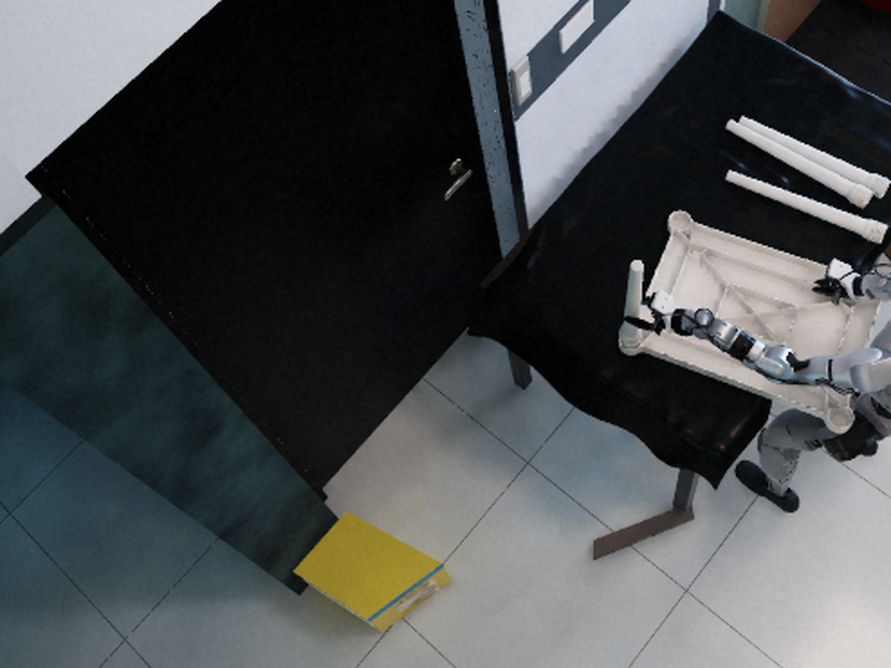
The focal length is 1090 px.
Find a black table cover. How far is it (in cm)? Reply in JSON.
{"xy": [783, 87], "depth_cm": 301.6}
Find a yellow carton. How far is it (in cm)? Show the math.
Pixel: (385, 584)
Edges: (321, 539), (420, 603)
Size in pixels = √((420 − 321)² + (603 − 539)²) = 118 px
Real size ≈ 34.9 cm
Distance = focal length × real size / size in pixels = 1090 × 34.9 / 118 = 322.4 cm
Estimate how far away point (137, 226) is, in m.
1.994
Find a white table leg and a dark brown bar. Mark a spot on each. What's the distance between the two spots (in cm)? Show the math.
White table leg: pixel (866, 231), depth ≈ 273.9 cm
Dark brown bar: pixel (603, 549), depth ≈ 319.3 cm
Gap across the image ≈ 110.1 cm
Depth gap = 319.3 − 273.9 = 45.4 cm
Total distance = √(gap across the image² + depth gap²) = √(110.1² + 45.4²) = 119.1 cm
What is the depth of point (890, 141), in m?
2.895
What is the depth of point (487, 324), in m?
2.915
